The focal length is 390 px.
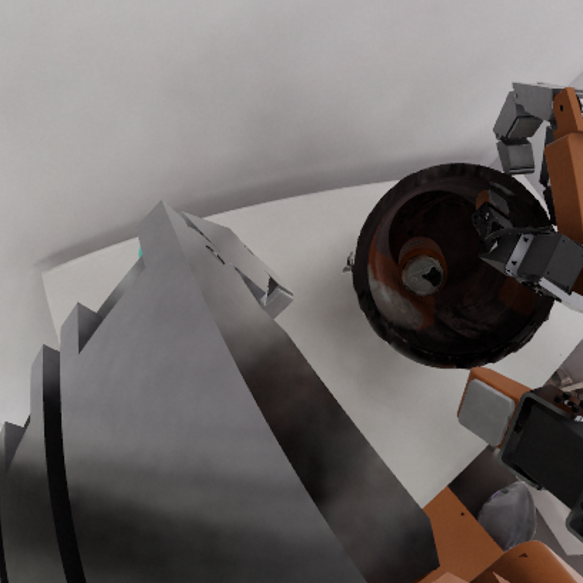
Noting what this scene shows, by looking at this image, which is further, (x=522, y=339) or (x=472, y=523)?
(x=472, y=523)

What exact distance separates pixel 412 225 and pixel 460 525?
2.565 feet

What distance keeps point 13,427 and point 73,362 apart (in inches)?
1.58

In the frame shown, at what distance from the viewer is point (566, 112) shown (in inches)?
7.57

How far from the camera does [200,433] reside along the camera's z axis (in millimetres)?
30

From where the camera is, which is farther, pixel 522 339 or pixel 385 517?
pixel 522 339

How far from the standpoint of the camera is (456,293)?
0.504 m

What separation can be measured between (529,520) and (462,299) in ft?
3.639

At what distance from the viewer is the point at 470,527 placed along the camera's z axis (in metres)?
0.794

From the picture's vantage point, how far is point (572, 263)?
0.622 ft

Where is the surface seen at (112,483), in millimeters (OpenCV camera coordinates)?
(-20, 19, 34)

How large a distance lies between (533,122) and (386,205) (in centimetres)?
15.6

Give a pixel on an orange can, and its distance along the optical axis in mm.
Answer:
(429,260), 461 mm

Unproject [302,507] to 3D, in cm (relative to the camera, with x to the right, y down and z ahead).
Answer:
(0.0, 1.4, 2.2)

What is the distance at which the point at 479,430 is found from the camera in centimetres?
14.0

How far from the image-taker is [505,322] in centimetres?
35.9

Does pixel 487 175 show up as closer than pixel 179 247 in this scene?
No

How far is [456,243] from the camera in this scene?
0.553 m
